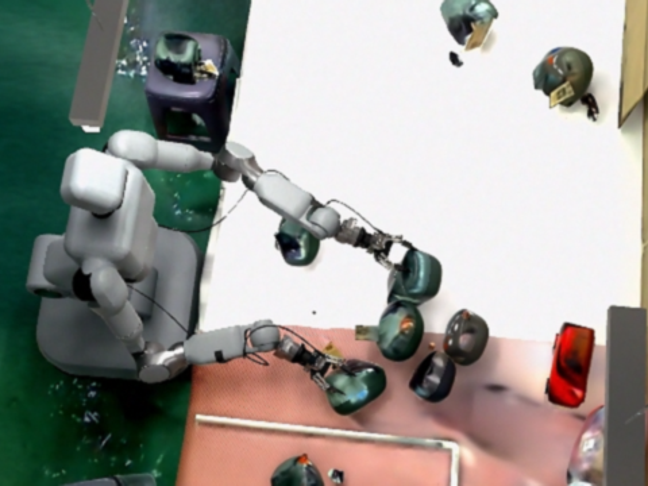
**Question:** Guess how far the spot at <139, 270> is from the lens. I need it in metres. Reply in plain English.
**Answer:** I'd estimate 2.97 m.

**Question:** How far off is the dark glossy pouch at <177, 53> from whoever took this picture, in metres? Reply in plain English.
**Answer:** Depth: 3.74 m.

**Question:** Camera distance of the spot at <645, 153>, in metres? Reply in plain English.
**Answer:** It's roughly 3.32 m from the lens.

**Question:** Depth reading at the spot at <205, 398>, in metres? Reply in plain English.
**Answer:** That's 3.16 m.

**Question:** What's the distance to the spot at <400, 413> from the camera position, in metres? Reply in plain English.
**Answer:** I'd say 3.10 m.

**Question:** What's the distance to the spot at <226, 177> from the camera position, in metres? Reply in plain English.
**Answer:** Estimated at 3.12 m.

**Question:** the depth at the spot at <471, 50>, in metres? Reply in plain English.
**Answer:** I'd estimate 3.43 m.

**Question:** What's the distance between the spot at <400, 413> and the dark glossy pouch at <177, 53>, in metres? Reply in plain English.
**Answer:** That's roughly 1.60 m.

